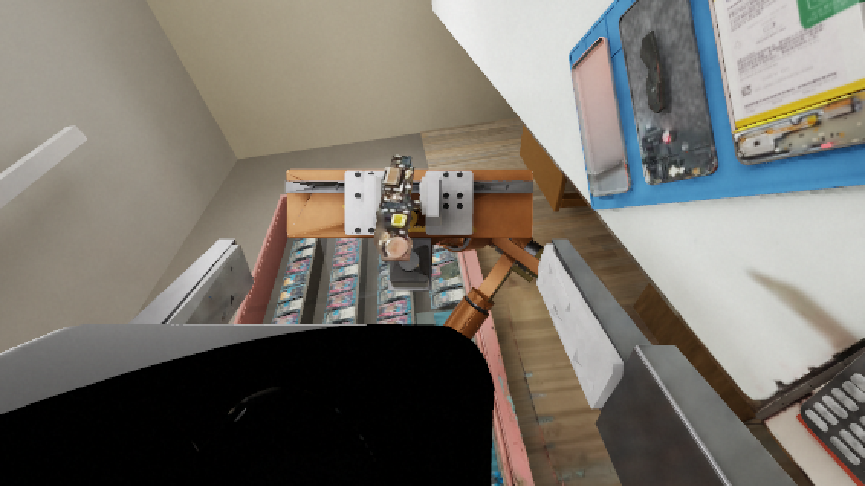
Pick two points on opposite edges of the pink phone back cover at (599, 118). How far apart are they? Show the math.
Physical size ≈ 16.2 cm
Opposite edges: (588, 49), (612, 193)
Apparent size = √((612 − 588)² + (193 − 49)²) = 146 px
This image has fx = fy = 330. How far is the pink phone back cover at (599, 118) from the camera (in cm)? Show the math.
Distance from the camera = focal length × physical size ÷ apparent size = 330 × 16.2 ÷ 146 = 36.6 cm
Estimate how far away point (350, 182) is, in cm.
19.1
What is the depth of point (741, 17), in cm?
19.7
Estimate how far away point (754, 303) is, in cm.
22.7
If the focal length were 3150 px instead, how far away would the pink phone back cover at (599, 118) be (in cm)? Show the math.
Distance from the camera = focal length × physical size ÷ apparent size = 3150 × 16.2 ÷ 146 = 349.5 cm
